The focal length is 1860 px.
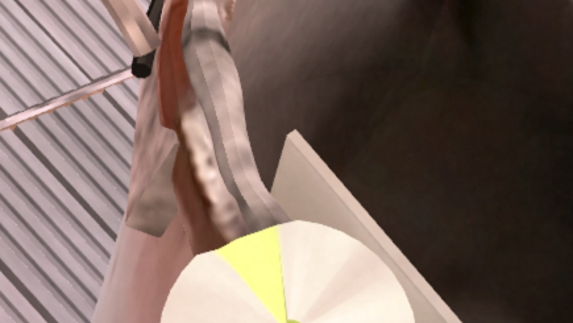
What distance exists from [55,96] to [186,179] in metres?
0.368

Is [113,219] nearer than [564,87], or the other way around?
[564,87]

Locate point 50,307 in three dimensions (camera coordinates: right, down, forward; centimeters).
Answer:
(-8.0, 5.0, 63.5)

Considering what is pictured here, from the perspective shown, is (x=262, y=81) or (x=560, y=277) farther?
(x=560, y=277)

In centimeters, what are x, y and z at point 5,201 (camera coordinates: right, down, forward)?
(-9.9, 1.4, 66.0)

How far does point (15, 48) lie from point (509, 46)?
22.7cm

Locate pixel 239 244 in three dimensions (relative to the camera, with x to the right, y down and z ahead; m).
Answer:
(-0.005, 0.009, 0.196)

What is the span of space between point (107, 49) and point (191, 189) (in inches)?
15.93

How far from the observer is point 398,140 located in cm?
56.3

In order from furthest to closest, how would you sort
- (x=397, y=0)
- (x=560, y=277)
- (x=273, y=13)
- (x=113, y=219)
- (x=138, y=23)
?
(x=113, y=219) > (x=560, y=277) > (x=397, y=0) > (x=273, y=13) > (x=138, y=23)

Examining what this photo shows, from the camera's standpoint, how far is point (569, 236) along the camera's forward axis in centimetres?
58.5

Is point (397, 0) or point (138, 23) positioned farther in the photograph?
point (397, 0)

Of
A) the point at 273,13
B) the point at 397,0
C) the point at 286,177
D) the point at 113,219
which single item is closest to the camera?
the point at 286,177

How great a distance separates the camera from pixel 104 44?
2.447ft

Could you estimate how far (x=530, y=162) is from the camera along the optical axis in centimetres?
58.6

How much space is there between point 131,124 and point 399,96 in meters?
0.186

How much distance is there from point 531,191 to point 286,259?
398mm

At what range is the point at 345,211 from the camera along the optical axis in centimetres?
32.7

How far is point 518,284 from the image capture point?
57.1 centimetres

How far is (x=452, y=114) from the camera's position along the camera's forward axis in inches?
22.61

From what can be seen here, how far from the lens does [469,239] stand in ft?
1.867

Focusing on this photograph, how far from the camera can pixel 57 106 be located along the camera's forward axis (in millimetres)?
708

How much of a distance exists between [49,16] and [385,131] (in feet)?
0.742
